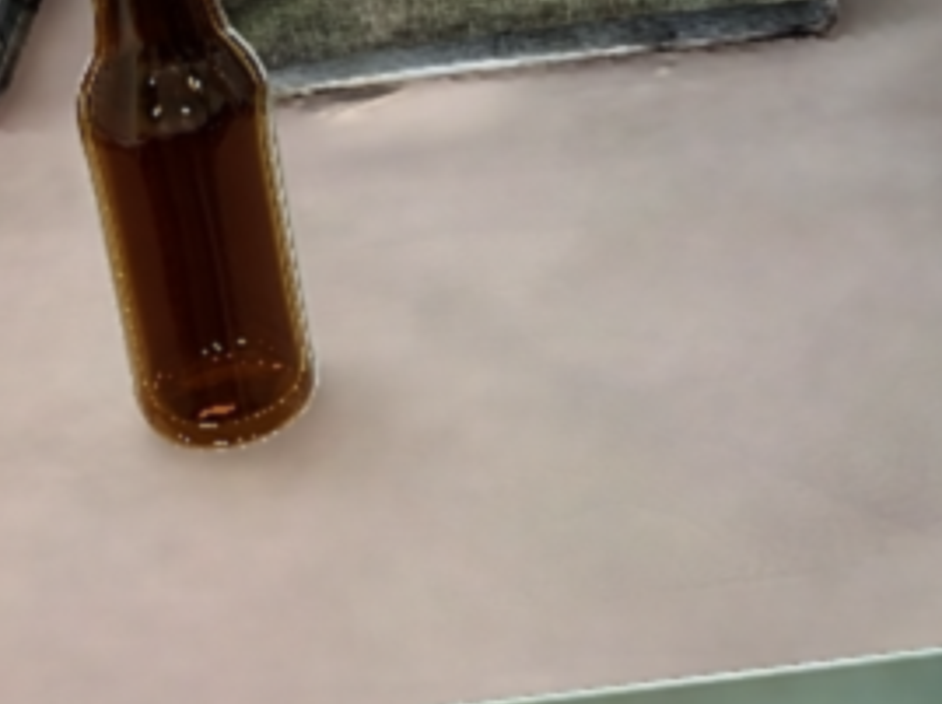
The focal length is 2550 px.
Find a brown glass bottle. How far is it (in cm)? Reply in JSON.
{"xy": [232, 309], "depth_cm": 70.6}
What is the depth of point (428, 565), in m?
0.68
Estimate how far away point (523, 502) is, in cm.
69.8
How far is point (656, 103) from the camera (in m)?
0.89
